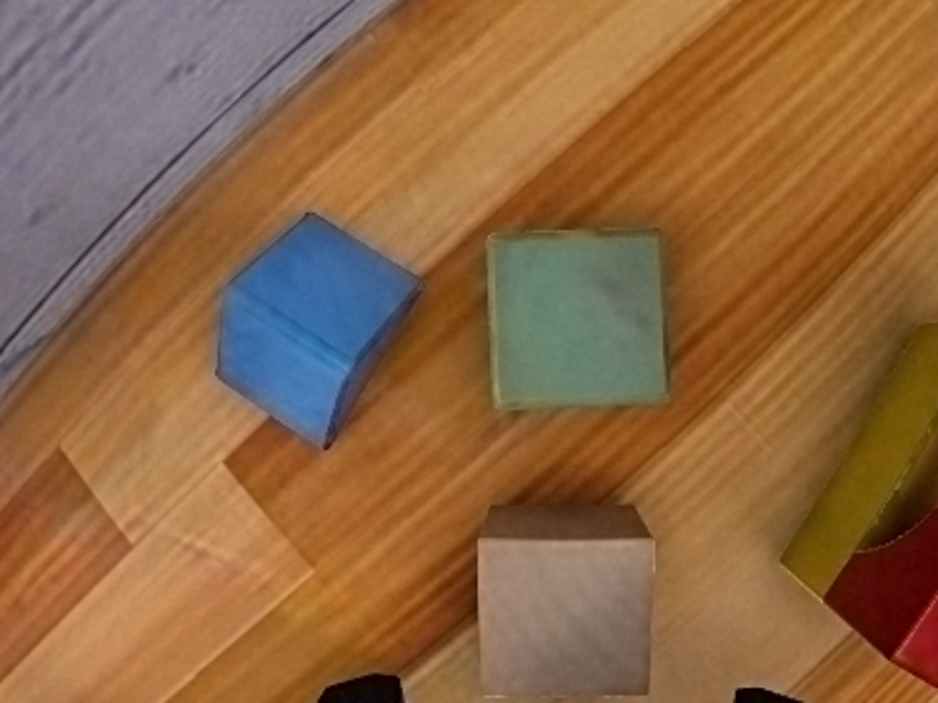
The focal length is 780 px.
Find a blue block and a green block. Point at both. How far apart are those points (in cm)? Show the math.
Blue block: pixel (298, 286), depth ≈ 14.0 cm
Green block: pixel (561, 348), depth ≈ 12.5 cm
Gap in the image plane ≈ 5.0 cm
Depth gap = 14.0 − 12.5 = 1.5 cm
Distance = √(gap in the image plane² + depth gap²) = √(5.0² + 1.5²) = 5.2 cm
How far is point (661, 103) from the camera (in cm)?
16.0
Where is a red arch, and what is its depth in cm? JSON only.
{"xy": [934, 606], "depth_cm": 9.3}
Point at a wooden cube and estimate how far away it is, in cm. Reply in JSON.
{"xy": [556, 584], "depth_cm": 12.2}
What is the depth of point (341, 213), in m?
0.16
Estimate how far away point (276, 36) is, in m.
0.14
